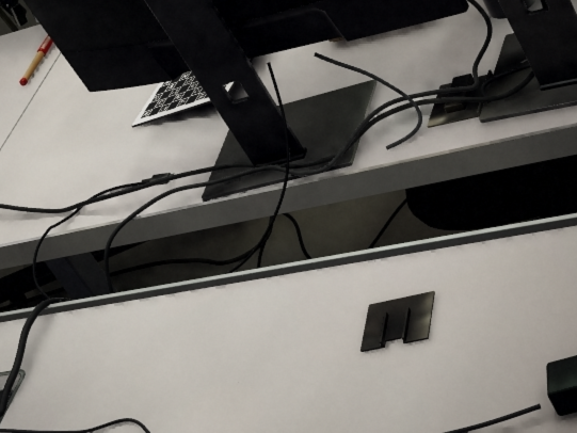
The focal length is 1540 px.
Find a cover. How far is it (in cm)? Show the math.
Pixel: (411, 315)
Edge pixels: (364, 328), (431, 314)
Size in the image = sqrt((431 - 364)**2 + (328 - 314)**2) = 68 px
Actual size ~ 8.0 cm
Depth = focal length * actual size / size in the image = 1540 * 8.0 / 68 = 181.2 cm
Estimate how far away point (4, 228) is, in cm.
233.1
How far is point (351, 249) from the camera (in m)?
3.17
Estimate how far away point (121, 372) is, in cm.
189.8
